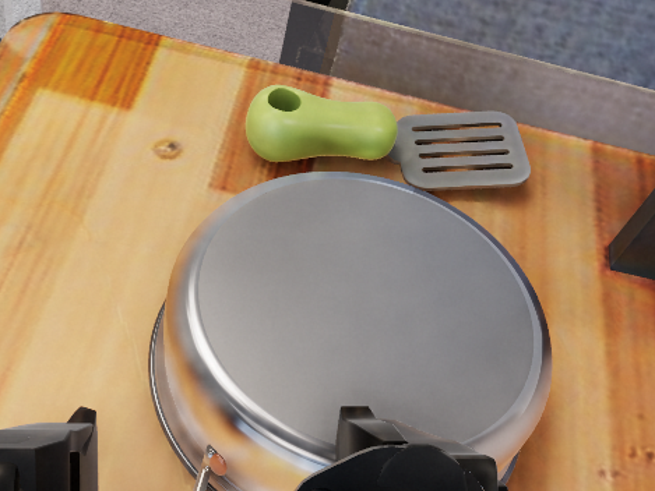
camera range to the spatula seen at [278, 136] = 25.1 cm
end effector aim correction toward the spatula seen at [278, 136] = 1.7 cm to the right and 8.1 cm up
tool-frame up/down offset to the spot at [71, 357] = 1.8 cm up
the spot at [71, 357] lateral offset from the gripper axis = 3.8 cm to the left
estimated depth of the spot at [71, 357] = 21.3 cm
